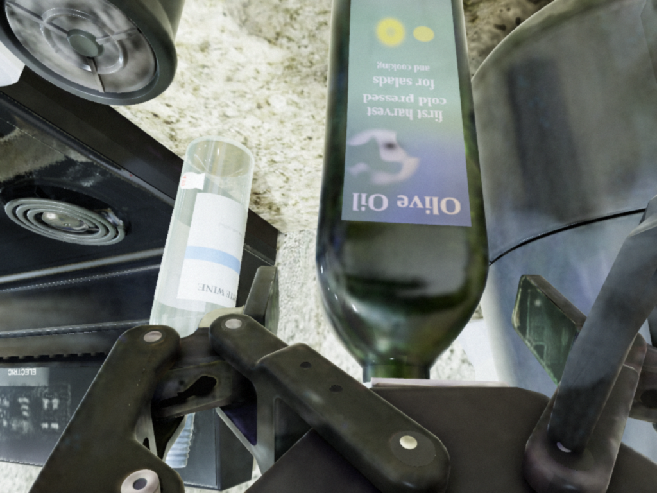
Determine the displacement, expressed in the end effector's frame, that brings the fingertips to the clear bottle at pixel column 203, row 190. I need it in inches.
5.7 in left, then 1.3 in down, then 10.1 in forward

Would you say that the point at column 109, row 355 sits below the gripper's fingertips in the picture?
yes

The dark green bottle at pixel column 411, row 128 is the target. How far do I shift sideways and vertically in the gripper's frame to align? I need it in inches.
0.5 in right, then 2.0 in up

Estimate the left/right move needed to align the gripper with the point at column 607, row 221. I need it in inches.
4.5 in right

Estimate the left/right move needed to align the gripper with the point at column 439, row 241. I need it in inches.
0.8 in right

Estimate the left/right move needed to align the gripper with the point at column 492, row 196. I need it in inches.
3.3 in right

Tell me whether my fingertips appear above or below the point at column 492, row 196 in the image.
below

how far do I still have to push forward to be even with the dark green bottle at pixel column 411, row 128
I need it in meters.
0.053 m

